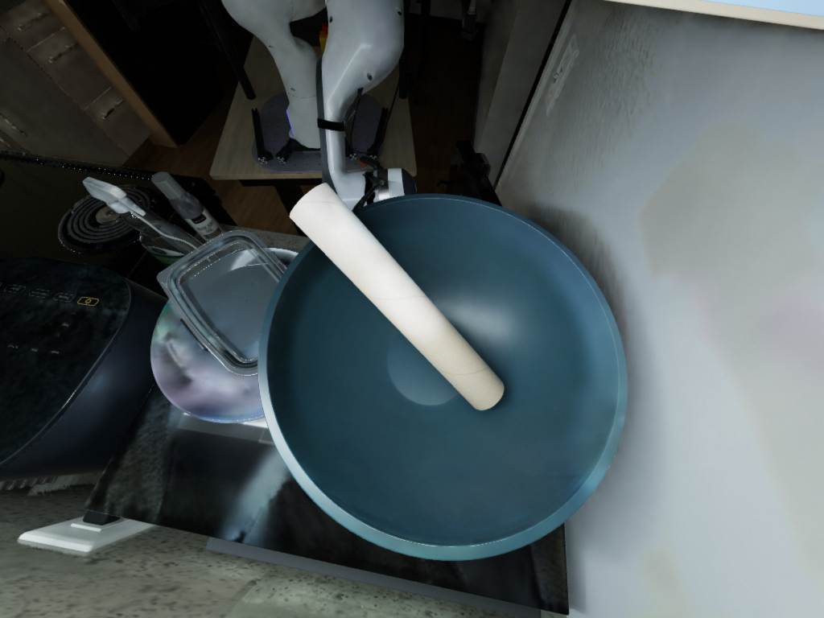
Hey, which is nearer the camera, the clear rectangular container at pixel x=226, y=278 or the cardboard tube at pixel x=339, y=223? The cardboard tube.
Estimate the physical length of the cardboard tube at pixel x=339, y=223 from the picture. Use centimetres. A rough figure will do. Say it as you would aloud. Twenty-six centimetres.
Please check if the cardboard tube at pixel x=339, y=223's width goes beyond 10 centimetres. No.
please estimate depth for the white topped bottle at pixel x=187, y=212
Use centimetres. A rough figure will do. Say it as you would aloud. Fifty-nine centimetres.
